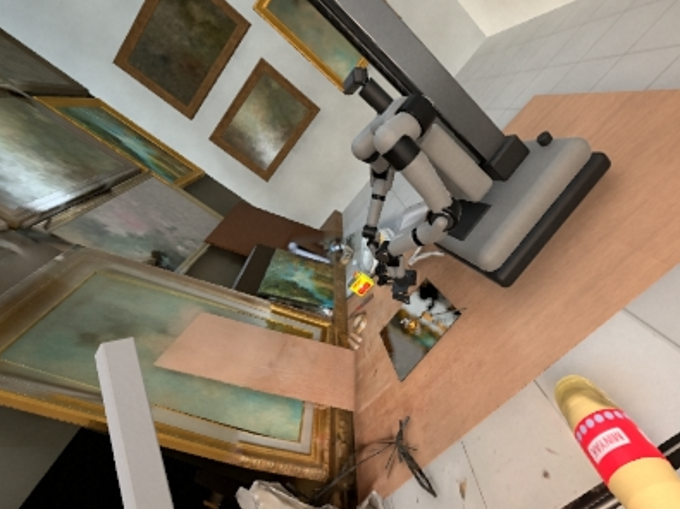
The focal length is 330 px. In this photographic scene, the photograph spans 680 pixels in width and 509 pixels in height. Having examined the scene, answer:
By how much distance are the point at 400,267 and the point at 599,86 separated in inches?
43.00

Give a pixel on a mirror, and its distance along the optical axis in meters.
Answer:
(405, 348), 1.291 meters

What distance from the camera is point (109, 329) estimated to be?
1341mm

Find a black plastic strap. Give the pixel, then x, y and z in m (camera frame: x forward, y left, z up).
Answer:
(407, 456), at (0.964, -0.216, -0.607)

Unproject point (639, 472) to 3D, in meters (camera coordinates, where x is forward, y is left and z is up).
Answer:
(0.457, -0.469, -0.337)

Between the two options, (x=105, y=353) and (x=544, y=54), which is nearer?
(x=105, y=353)

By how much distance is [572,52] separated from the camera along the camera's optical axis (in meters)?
1.534

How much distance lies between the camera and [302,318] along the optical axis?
177.1cm

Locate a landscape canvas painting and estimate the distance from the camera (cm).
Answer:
(319,281), 221.2 cm

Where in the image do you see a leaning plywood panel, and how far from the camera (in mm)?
(229,343), 1461 mm

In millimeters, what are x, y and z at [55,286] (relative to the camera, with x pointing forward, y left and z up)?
(1411, 1078, -125)

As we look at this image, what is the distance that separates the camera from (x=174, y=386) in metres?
1.231

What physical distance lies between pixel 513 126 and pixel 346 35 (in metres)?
1.085

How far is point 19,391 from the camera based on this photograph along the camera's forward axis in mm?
1042

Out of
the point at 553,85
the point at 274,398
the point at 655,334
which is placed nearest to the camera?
the point at 655,334

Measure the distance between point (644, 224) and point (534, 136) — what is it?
2.564ft

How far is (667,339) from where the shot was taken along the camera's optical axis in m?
0.595

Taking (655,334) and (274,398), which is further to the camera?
(274,398)

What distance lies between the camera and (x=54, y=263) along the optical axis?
147.8 centimetres

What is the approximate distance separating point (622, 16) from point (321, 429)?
2.199 meters

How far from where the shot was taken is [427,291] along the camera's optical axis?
54.57 inches
